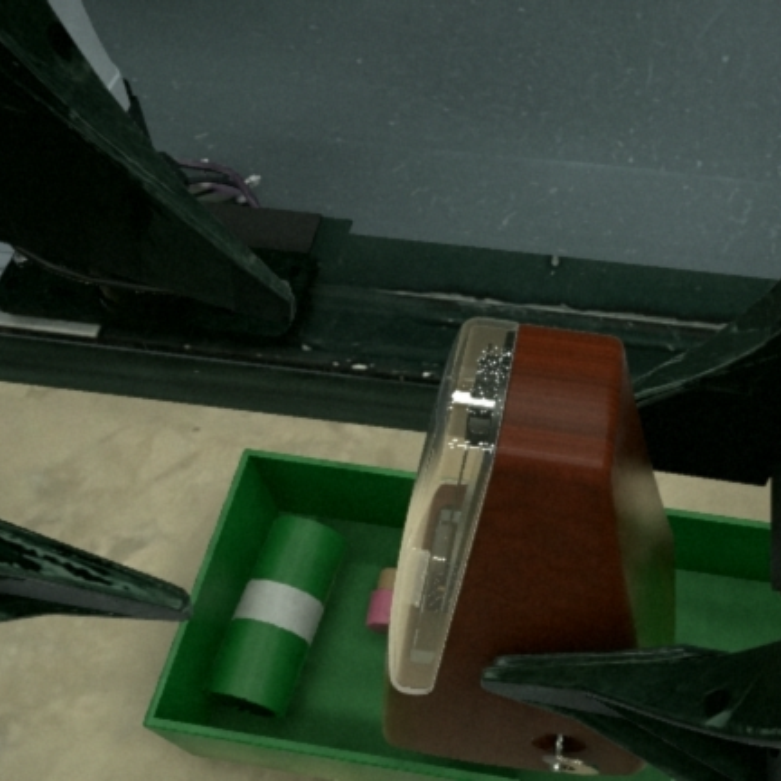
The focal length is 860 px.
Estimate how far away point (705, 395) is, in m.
0.241
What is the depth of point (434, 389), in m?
0.557
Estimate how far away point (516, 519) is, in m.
0.194
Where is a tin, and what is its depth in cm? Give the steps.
Location: (268, 640)
Endpoints: (239, 710), (319, 522)
Span in the image = √((319 − 239)² + (710 − 522)²) = 204 px
Actual span ≈ 10.0 cm
Distance = focal length × actual span ÷ span in the image = 860 × 10.0 ÷ 204 = 42.2 cm
